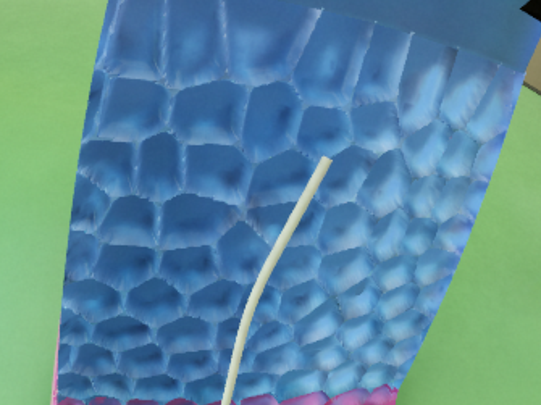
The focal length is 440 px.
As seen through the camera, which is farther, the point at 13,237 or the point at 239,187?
the point at 13,237

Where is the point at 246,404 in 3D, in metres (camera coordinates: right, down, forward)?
(-0.007, 0.066, 0.136)

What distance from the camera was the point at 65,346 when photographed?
0.102 m

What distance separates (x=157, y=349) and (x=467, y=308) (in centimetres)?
18.8

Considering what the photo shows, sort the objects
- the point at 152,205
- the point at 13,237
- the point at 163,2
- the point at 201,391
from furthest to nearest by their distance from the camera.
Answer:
1. the point at 13,237
2. the point at 201,391
3. the point at 152,205
4. the point at 163,2

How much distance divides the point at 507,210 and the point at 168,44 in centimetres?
34.3

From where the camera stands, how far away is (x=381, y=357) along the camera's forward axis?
13.6 cm

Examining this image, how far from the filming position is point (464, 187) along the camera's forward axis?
10.7 cm

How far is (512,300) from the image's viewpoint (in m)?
0.249

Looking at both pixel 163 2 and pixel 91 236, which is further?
pixel 91 236

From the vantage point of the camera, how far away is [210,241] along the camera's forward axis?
9.4 centimetres

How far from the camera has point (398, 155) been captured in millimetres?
97

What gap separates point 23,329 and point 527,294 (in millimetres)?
290

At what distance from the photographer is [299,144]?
0.088 metres

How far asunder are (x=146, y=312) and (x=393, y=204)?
65 mm

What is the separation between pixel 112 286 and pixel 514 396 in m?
0.206

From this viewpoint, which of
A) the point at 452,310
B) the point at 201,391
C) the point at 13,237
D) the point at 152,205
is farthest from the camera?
the point at 452,310

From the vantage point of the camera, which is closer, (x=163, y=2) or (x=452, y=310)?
(x=163, y=2)

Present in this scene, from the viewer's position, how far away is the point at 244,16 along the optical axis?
7.5 cm

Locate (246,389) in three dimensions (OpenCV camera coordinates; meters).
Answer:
(-0.006, 0.058, 0.129)

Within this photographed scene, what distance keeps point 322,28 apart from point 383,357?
0.339 ft

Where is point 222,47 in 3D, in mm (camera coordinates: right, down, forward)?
(-8, -27, 74)

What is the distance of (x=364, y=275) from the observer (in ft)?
0.369
